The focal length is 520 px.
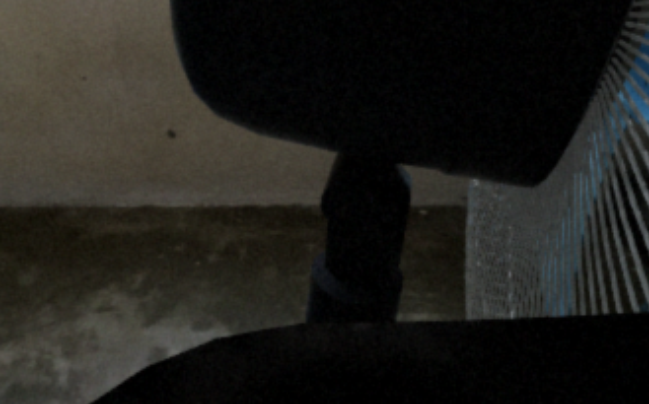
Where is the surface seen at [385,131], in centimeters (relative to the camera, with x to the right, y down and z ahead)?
(2.0, -2.5, 18.7)

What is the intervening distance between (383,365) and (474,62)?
15.3cm

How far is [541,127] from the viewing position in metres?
0.18

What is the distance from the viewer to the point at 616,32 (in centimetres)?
15.8

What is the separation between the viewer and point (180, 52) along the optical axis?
186mm

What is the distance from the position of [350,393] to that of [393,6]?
145 millimetres

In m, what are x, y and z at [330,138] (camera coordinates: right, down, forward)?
(0.001, -0.024, 0.196)

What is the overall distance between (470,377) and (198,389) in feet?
0.05

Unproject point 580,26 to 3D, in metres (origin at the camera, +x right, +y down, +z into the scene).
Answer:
(0.072, -0.050, 0.158)

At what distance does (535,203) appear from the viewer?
0.22m

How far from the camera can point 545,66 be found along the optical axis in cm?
16.5

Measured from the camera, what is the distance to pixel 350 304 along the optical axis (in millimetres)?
228

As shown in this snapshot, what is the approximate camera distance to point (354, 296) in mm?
230

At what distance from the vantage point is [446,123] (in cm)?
18.1

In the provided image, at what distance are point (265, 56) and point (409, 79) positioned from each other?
0.157 feet

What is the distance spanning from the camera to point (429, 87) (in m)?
0.17
